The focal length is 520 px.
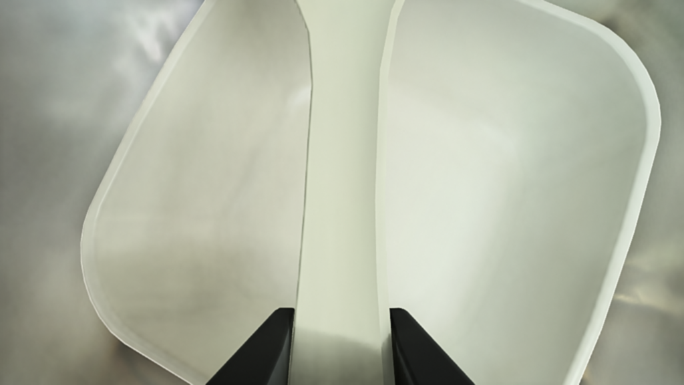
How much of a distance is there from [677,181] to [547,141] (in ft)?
0.140

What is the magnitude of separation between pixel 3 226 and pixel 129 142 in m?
0.054

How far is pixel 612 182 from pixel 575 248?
2.3 cm

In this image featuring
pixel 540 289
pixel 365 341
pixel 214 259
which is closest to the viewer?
pixel 365 341

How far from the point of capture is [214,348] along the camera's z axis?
157 millimetres

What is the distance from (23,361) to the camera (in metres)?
0.161

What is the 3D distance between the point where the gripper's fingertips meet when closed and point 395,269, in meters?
0.105

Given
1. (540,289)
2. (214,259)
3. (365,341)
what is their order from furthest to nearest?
(214,259)
(540,289)
(365,341)

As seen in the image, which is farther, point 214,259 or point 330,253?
point 214,259

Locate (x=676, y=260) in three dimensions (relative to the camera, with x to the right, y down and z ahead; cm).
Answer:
(10.8, 2.2, 16.7)

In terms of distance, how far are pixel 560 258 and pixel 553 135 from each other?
46 mm

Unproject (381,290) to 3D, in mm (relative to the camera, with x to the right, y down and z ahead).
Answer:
(6, 14, 73)

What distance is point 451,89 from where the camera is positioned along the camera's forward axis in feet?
0.650

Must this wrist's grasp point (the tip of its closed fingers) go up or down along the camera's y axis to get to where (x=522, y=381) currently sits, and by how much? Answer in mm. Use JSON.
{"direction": "down", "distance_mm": 30}

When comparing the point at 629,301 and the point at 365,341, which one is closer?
the point at 365,341

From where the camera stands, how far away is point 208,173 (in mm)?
188

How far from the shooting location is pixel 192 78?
0.568 feet

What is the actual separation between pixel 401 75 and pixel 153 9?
0.097m

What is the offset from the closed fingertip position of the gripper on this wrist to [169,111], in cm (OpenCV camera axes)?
(-5.6, -5.1, 8.0)

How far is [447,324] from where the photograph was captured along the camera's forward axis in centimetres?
18.3

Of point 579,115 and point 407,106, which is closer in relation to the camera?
point 579,115

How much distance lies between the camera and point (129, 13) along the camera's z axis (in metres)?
0.192

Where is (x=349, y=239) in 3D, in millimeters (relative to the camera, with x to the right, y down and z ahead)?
(1, 7, 78)

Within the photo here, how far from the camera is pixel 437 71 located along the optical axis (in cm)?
19.6

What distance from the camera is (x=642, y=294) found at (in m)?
0.171

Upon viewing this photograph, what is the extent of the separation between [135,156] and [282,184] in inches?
2.28

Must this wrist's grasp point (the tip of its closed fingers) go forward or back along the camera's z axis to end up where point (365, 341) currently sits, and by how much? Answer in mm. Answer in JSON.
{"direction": "back", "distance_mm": 17}
